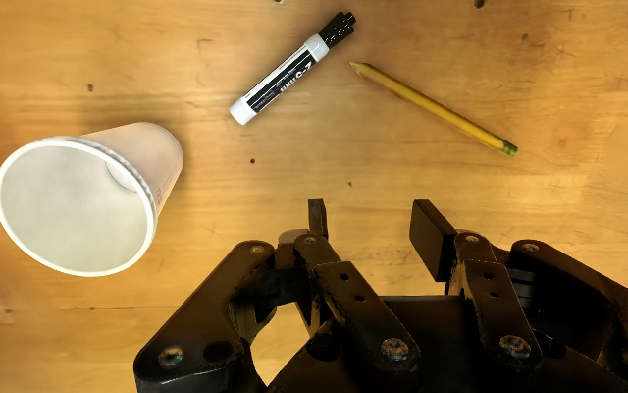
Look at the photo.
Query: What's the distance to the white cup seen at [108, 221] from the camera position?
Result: 276 millimeters.
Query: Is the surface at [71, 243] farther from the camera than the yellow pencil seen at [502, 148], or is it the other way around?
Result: Farther: the yellow pencil seen at [502, 148]
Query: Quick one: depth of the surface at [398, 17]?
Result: Estimated at 286 millimeters.
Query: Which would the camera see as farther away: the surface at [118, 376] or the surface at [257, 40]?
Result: The surface at [118, 376], by depth.
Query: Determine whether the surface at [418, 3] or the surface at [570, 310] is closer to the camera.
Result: The surface at [570, 310] sits closer.
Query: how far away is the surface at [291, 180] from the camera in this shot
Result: Somewhere near 337 millimeters.
